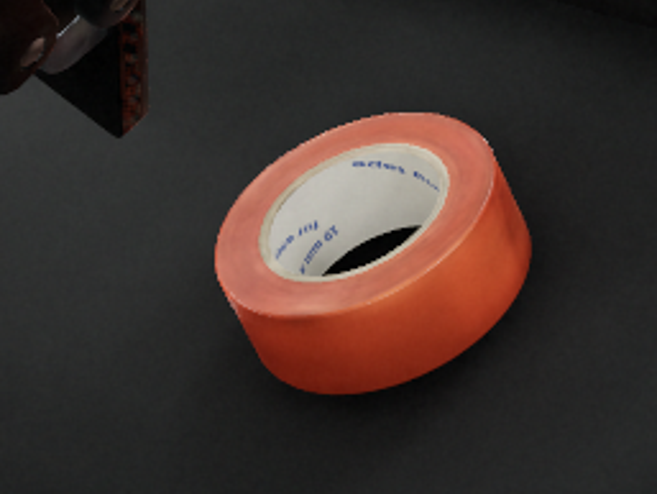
- the small red tape roll located at column 346, row 313 z-depth: 0.572 m
- measured distance the surface at column 476, row 162 to the small red tape roll located at column 346, row 313: 0.038 m
- measured depth of the surface at column 405, row 49: 0.660 m
- the surface at column 24, row 444 camera range: 0.612 m
- measured depth of the surface at column 476, row 162: 0.588 m
- distance camera to the surface at column 653, row 459: 0.545 m
